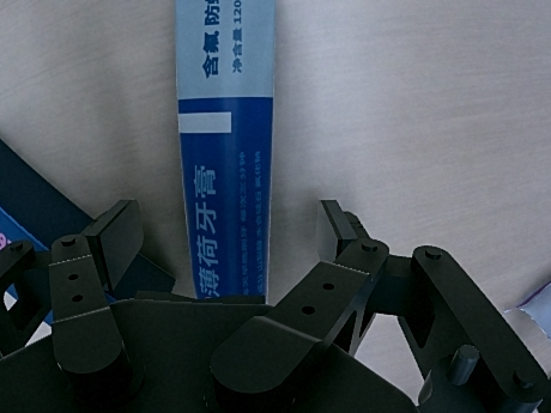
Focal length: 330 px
The camera sees point x=243, y=22 at a depth of 0.121 m.
The straight-line distance between point x=318, y=232 and point x=424, y=103 is 0.081 m.
Measured in 3D, the distance from point x=306, y=103 to point x=243, y=22 is 0.045 m.
Along the camera's viewing axis, point x=424, y=103 is 0.145 m out.
